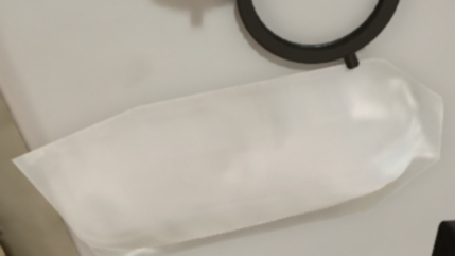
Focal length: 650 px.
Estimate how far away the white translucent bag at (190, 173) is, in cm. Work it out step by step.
Real size: about 15.3 cm
Opposite edges: (52, 205), (443, 115)
Size in the image = sqrt((443 - 52)^2 + (205 - 115)^2) = 401 px
Depth = focal length * real size / size in the image = 650 * 15.3 / 401 = 24.8 cm
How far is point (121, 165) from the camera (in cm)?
24.2
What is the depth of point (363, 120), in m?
0.230
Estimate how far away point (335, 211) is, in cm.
27.0
